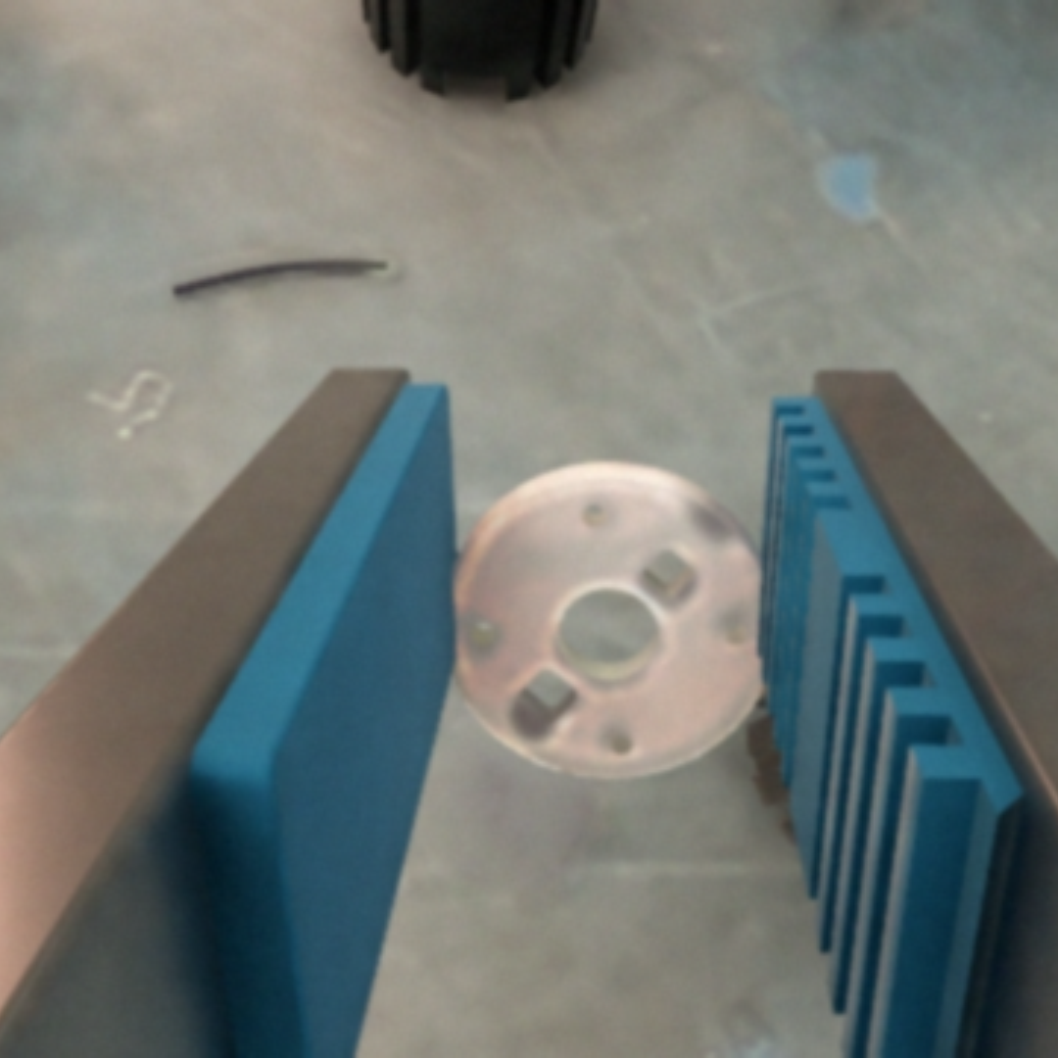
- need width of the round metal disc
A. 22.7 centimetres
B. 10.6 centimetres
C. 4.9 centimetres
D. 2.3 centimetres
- D
